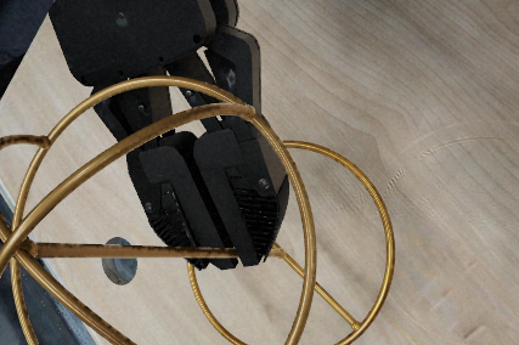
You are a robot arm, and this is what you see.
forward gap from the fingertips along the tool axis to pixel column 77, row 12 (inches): 3
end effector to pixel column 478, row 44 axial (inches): 8
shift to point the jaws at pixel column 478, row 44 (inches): 9 right, 5 up
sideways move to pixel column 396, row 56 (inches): 7 right
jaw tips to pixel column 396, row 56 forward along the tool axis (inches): 9
